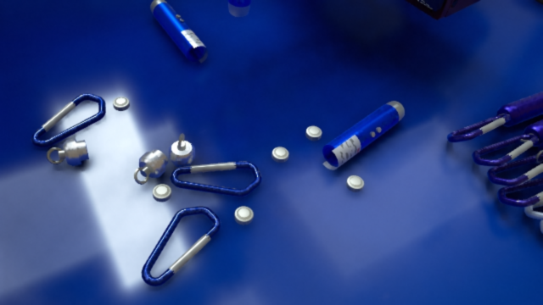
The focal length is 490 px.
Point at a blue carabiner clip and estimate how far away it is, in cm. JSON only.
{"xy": [193, 185], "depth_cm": 23.9}
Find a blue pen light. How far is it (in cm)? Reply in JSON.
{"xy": [192, 50], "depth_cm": 31.4}
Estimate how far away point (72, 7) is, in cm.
33.5
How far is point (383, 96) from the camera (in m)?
0.304
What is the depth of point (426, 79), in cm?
32.0
